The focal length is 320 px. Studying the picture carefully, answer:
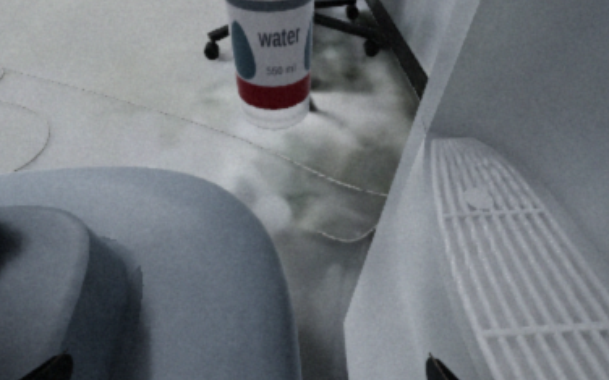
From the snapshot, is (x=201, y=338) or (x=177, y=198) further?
(x=177, y=198)

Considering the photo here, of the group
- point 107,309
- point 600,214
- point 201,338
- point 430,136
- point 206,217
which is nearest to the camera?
point 600,214

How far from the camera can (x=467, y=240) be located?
0.151m

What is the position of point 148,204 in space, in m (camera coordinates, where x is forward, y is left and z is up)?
(0.361, 0.178, -0.017)

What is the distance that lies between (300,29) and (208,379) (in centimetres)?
27.0

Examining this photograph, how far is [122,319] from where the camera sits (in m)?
0.262

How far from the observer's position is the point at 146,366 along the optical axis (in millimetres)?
249

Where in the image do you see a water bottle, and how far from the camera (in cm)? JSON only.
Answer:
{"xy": [264, 16], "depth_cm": 21.0}

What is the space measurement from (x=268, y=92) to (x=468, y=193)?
6.24 inches

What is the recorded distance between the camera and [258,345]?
0.272m

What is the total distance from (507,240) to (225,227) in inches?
10.54

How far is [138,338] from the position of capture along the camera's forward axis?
26.1 centimetres

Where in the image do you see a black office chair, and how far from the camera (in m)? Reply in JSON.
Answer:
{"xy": [329, 21], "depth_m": 1.105}

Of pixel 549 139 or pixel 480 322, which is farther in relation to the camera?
pixel 549 139

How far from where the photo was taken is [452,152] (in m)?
0.189

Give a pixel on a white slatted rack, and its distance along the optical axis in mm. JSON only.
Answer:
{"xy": [556, 358], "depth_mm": 118}

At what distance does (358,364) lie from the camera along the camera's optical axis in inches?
15.83

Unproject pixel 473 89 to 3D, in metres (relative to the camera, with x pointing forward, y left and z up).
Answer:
(0.180, -0.090, 0.054)

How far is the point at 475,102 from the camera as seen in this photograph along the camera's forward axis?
185 mm

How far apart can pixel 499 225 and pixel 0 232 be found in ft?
1.105
